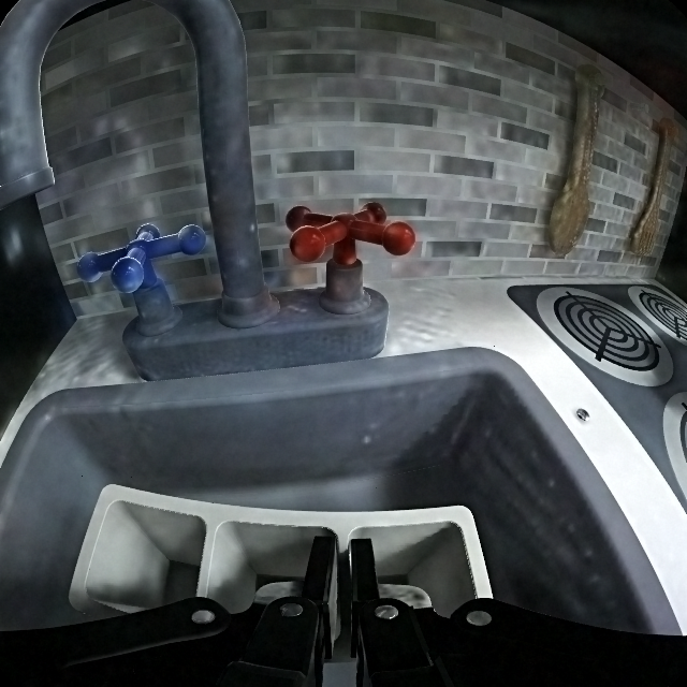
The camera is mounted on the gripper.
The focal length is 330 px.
depth margin pixel <334, 221> over pixel <23, 186> (centimeters): 7.6
the faucet at <223, 125> distance from lens (centimeters): 8.7
the red cross tap handle at <346, 232> depth from viewpoint (centimeters): 12.2
the blue cross tap handle at <126, 277> distance from lens (centimeters): 9.2
pixel <94, 535> observed depth (centimeters): 7.5
camera depth of pixel <367, 542> (centimeters): 9.0
depth of pixel <302, 223> (centimeters): 13.3
